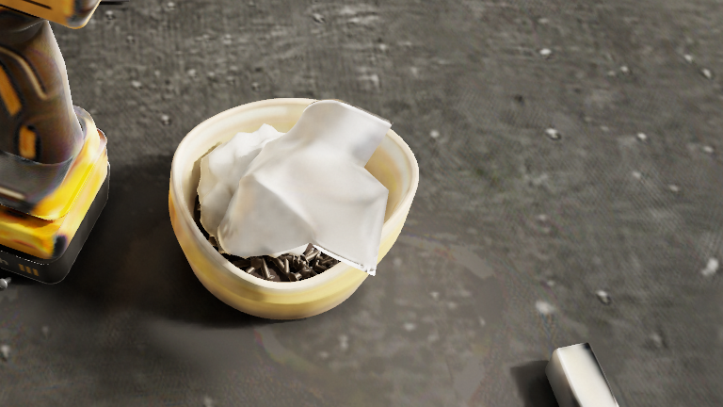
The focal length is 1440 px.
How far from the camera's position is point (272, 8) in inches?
32.41

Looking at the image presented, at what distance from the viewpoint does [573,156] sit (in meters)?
0.790

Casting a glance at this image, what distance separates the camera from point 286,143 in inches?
25.05

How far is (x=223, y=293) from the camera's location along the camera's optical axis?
2.226 ft

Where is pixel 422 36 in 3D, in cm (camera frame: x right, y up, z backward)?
(3.5, 9.6, -82.8)

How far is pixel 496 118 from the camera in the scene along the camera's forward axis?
799mm

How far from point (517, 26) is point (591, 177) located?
0.372 feet

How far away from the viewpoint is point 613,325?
2.382ft

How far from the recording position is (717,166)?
0.802 metres

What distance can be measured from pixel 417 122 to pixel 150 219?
0.160 meters

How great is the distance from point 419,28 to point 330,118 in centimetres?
24.2

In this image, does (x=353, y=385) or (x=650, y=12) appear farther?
(x=650, y=12)

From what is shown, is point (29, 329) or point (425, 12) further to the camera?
point (425, 12)

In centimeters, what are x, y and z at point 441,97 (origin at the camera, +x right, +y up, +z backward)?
(4.4, 5.9, -80.2)

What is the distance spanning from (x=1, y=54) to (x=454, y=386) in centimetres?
26.2

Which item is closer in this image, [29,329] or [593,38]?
[29,329]

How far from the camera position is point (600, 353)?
0.715 meters
